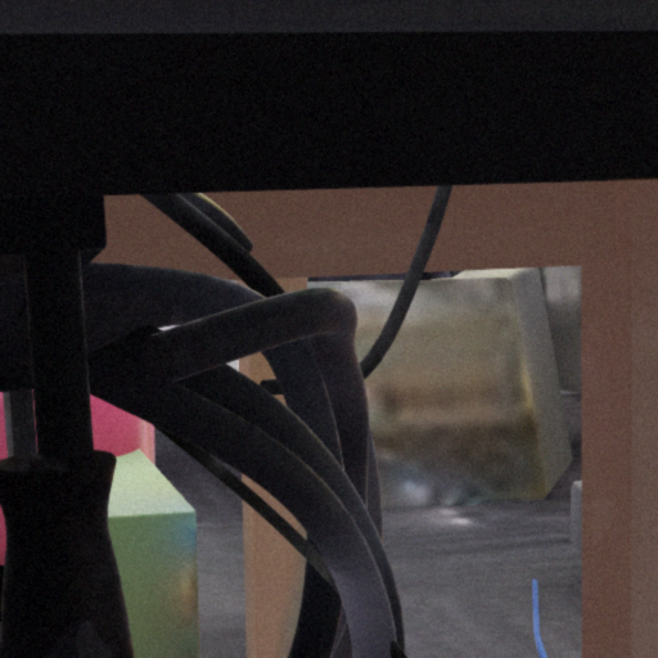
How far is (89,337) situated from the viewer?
0.31 m

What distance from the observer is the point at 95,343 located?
31.1 centimetres

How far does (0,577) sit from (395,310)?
171.9 centimetres

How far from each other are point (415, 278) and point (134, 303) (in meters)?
0.10

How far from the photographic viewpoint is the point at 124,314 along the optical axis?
1.035 ft

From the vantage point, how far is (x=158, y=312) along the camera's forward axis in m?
0.32

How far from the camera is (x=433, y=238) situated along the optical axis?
40.4 cm

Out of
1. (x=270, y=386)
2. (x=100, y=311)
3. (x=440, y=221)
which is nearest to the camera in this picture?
(x=100, y=311)

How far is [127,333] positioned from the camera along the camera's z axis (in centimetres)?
31.8

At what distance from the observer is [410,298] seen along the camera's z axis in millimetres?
402

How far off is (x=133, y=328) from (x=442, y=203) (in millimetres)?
112

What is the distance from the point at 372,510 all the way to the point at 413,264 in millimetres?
60

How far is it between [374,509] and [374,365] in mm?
34

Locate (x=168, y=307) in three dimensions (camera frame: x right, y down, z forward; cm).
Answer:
(-3.1, -0.4, 32.5)

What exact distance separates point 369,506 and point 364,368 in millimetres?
33

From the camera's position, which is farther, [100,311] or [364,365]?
[364,365]

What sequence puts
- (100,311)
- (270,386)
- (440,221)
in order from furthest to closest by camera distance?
(440,221)
(270,386)
(100,311)

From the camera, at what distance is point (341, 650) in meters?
0.40

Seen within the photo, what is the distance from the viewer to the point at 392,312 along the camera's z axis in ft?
1.32

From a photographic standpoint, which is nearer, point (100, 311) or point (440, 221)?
point (100, 311)

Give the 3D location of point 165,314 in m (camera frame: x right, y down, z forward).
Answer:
(-0.032, -0.003, 0.324)

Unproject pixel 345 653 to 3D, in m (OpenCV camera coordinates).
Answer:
(0.004, 0.077, 0.396)

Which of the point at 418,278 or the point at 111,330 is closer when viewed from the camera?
the point at 111,330
